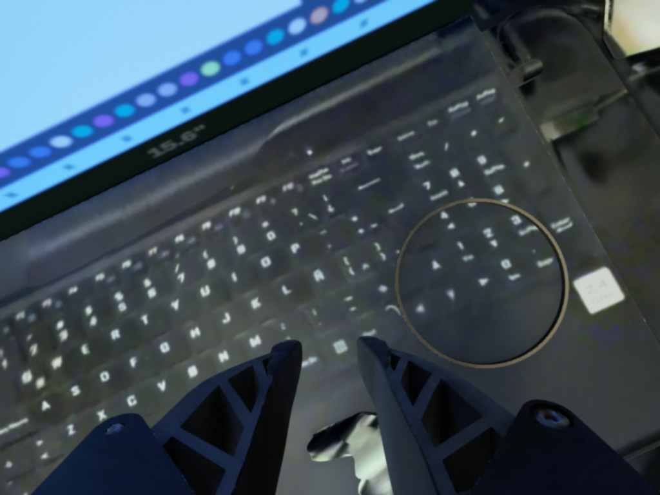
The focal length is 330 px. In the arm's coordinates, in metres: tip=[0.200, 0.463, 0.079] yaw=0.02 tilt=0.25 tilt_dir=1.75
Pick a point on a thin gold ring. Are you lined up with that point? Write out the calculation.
Thin gold ring: at (548, 336)
Where the gripper would land: (336, 330)
Error right in the picture ≈ 0.107 m
Error up in the picture ≈ -0.005 m
Picture right, in the arm's axes = (cos(yaw), sin(yaw)) = (cos(0.02), sin(0.02)) = (1.000, 0.020)
Picture up, in the arm's axes = (-sin(yaw), cos(yaw)) = (-0.020, 1.000)
Move = error right * picture right + error up * picture up = 0.107 * (1.000, 0.020) + (-0.005) * (-0.020, 1.000) = (0.107, -0.003) m
Target = tip + move = (0.200, 0.463) + (0.107, -0.003) = (0.307, 0.460) m
Length of the move = sqrt(0.107^2 + (-0.003)^2) = 0.107 m
Lined up (within 0.02 m)? 0.107 >= 0.02, so no
